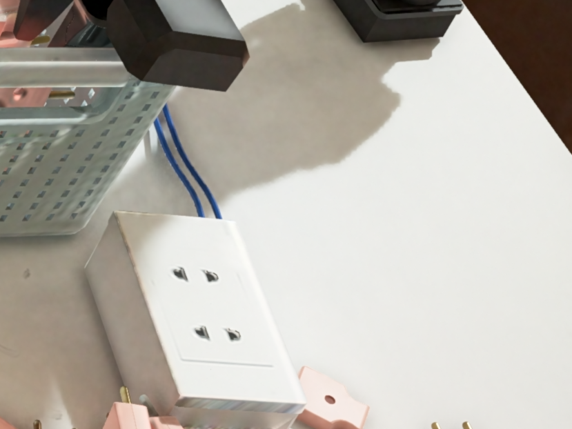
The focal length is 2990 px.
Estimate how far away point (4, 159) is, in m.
1.43
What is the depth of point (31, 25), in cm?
146.4
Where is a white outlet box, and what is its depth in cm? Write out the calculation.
Location: (179, 292)
Endpoints: (116, 363), (269, 303)
Apparent span = sqrt((269 - 116)^2 + (363 - 303)^2) = 164 px
Real span: about 8.1 cm
Depth = focal length * real span / apparent span = 2990 * 8.1 / 164 = 147.7 cm
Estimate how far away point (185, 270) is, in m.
1.46
